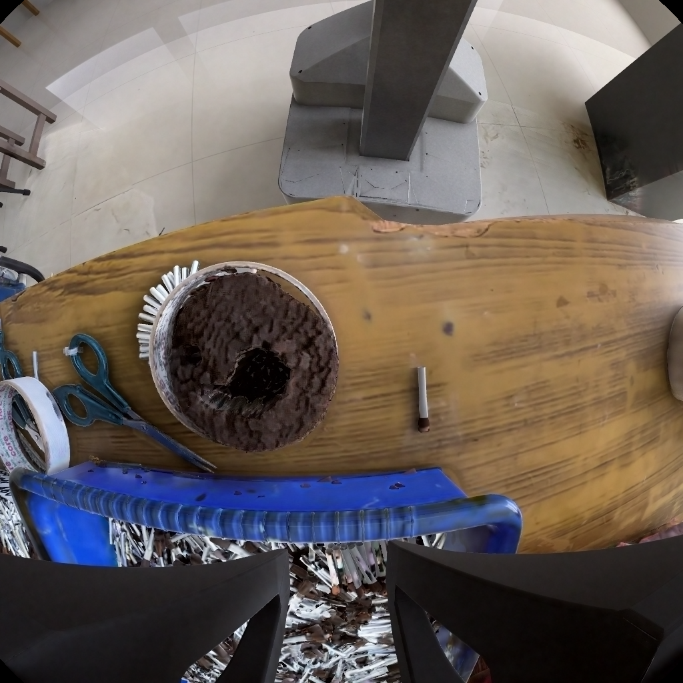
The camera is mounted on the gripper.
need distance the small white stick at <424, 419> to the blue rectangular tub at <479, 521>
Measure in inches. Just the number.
2.8
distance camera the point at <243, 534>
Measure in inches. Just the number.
3.8
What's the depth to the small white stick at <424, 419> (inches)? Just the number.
6.4
